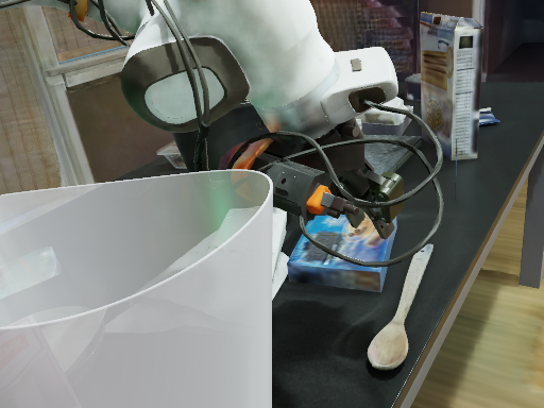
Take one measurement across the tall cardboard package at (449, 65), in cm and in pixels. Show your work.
Actual size ≈ 31.2 cm
Opposite edges: (445, 156), (452, 16)
Size in the image = √((452 - 445)² + (156 - 16)²) = 140 px
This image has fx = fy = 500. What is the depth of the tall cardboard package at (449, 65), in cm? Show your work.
Depth = focal length × actual size / size in the image = 500 × 31.2 / 140 = 111.4 cm
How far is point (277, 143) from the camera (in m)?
0.478
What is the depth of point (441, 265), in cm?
77.7
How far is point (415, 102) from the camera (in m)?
1.616
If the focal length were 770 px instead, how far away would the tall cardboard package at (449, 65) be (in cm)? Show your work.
Depth = focal length × actual size / size in the image = 770 × 31.2 / 140 = 171.6 cm
